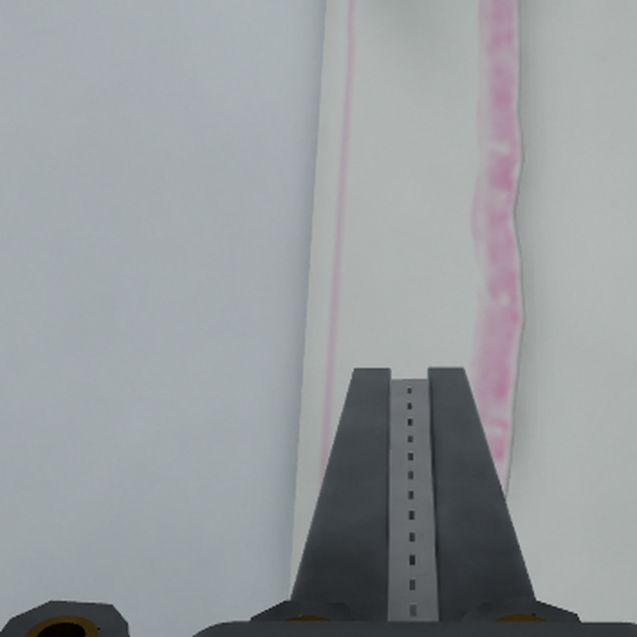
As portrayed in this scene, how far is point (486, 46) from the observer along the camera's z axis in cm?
37.2

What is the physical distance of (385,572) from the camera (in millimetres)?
131

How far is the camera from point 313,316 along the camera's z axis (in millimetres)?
346

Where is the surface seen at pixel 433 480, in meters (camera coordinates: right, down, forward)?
(0.012, 0.017, 0.147)

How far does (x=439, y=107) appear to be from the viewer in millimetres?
366

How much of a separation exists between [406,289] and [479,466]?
19.5 cm

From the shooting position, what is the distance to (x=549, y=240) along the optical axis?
0.348 m

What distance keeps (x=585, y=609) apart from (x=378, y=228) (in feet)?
0.357

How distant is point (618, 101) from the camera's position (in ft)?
1.197

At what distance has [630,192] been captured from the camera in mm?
352

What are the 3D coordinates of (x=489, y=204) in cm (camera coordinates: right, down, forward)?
(4.4, -2.9, 34.9)

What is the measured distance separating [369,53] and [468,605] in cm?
27.1

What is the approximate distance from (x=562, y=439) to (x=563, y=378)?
1.6 centimetres

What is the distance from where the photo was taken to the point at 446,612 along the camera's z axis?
4.91 inches

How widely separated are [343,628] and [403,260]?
28.6 centimetres

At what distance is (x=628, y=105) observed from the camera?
364 millimetres

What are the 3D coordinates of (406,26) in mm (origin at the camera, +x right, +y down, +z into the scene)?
(25, -81, 380)

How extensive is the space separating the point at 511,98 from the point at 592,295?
60 mm
